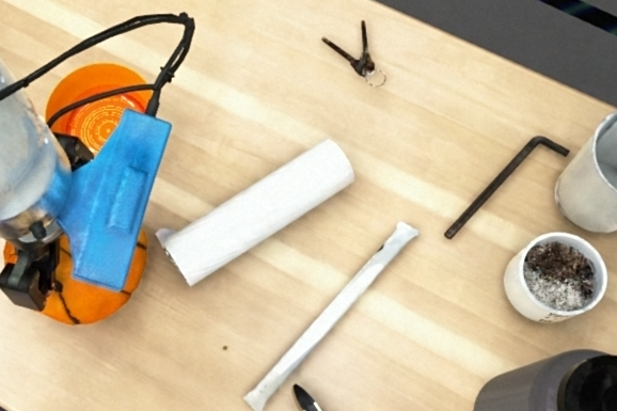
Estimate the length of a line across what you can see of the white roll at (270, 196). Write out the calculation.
Physical size ≈ 20.4 cm
Edge pixels: (172, 259), (342, 151)
Size in the image = √((342 − 172)² + (259 − 151)²) = 201 px
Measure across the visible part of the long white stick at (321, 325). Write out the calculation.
Physical size ≈ 24.6 cm
Edge pixels: (250, 406), (410, 226)
Size in the image = √((410 − 250)² + (406 − 226)²) = 241 px
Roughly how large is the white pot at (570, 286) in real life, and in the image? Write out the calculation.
Physical size ≈ 9.2 cm
Edge pixels: (509, 300), (599, 255)
Size in the image = √((599 − 509)² + (300 − 255)²) = 101 px
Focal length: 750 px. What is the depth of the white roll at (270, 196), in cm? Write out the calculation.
Distance = focal length × physical size ÷ size in the image = 750 × 20.4 ÷ 201 = 76.1 cm
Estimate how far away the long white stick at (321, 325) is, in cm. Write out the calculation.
Distance = focal length × physical size ÷ size in the image = 750 × 24.6 ÷ 241 = 76.6 cm
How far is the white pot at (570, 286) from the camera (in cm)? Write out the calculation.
Distance = focal length × physical size ÷ size in the image = 750 × 9.2 ÷ 101 = 68.3 cm
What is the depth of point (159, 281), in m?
0.785
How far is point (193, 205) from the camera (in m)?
0.807
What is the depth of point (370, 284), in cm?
77.0
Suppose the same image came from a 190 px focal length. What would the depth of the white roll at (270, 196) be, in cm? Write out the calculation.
Distance = focal length × physical size ÷ size in the image = 190 × 20.4 ÷ 201 = 19.3 cm
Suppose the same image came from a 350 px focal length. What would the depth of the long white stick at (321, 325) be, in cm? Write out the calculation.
Distance = focal length × physical size ÷ size in the image = 350 × 24.6 ÷ 241 = 35.7 cm
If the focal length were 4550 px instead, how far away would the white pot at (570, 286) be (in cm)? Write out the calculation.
Distance = focal length × physical size ÷ size in the image = 4550 × 9.2 ÷ 101 = 414.5 cm
